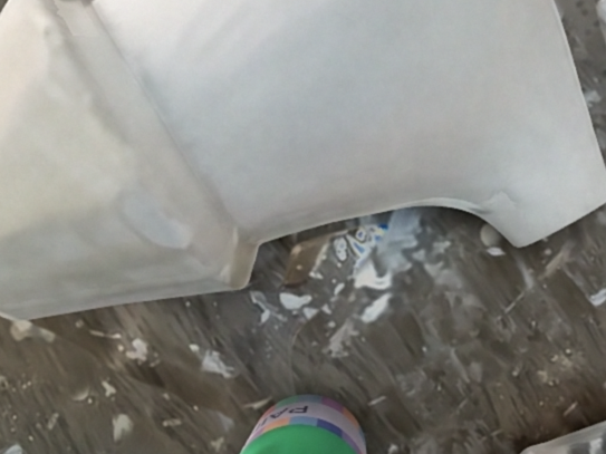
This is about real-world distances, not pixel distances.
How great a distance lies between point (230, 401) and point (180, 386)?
18 millimetres

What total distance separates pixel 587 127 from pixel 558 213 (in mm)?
25

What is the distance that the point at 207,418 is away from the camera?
0.214 metres

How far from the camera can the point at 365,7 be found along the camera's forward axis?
0.138m

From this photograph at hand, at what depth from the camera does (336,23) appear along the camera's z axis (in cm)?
13.9

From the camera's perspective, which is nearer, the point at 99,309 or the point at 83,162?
the point at 83,162

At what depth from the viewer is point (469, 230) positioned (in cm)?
21.1

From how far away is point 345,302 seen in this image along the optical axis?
21.3 centimetres

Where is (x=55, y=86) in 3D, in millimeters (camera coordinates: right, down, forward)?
(-52, -29, 143)

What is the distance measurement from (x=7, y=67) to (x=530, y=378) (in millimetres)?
178

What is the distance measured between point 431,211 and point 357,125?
7.6cm

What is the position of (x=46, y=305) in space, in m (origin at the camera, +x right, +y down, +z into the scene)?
(-0.067, 0.021, 0.170)

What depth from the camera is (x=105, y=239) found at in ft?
0.495

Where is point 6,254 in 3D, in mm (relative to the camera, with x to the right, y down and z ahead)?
(-71, 8, 158)

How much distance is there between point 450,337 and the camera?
0.209m

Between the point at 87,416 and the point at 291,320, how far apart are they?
78mm

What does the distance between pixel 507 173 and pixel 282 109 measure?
0.064 m

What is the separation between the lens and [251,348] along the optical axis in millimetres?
214

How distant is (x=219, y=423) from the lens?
0.214 meters
